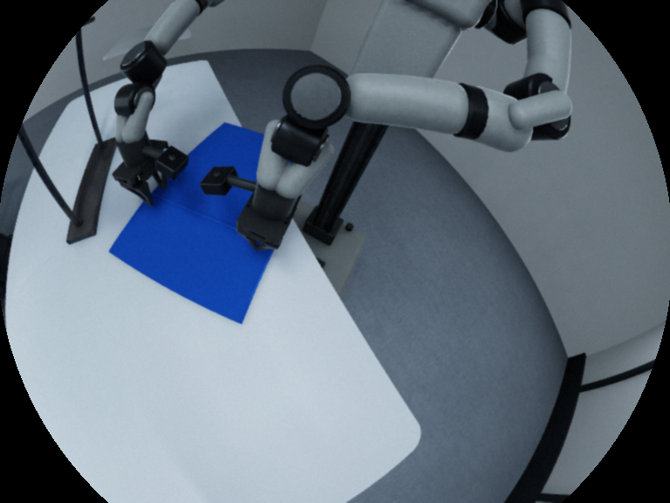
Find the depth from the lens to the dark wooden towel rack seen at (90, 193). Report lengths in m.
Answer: 0.303
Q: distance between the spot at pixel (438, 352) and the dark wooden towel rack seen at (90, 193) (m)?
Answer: 1.698
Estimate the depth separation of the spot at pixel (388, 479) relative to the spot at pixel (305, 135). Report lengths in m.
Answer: 0.563
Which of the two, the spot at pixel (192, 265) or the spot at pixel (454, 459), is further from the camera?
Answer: spot at pixel (454, 459)
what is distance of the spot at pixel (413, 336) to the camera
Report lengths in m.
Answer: 1.257
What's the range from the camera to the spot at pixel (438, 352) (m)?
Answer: 1.253
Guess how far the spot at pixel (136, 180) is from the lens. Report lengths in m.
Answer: 0.279
